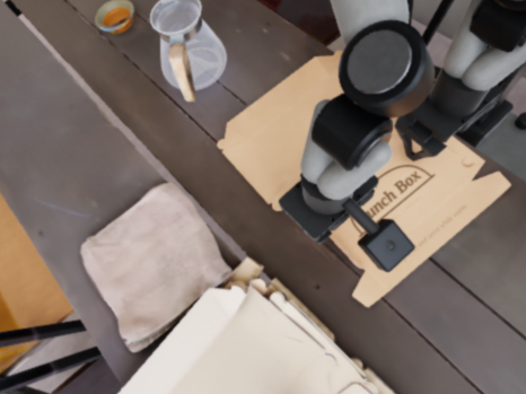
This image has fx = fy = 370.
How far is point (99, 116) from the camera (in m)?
0.68
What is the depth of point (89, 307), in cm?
55.0
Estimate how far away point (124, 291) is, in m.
0.53
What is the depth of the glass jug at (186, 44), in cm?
62.3
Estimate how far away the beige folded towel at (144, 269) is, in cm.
53.0
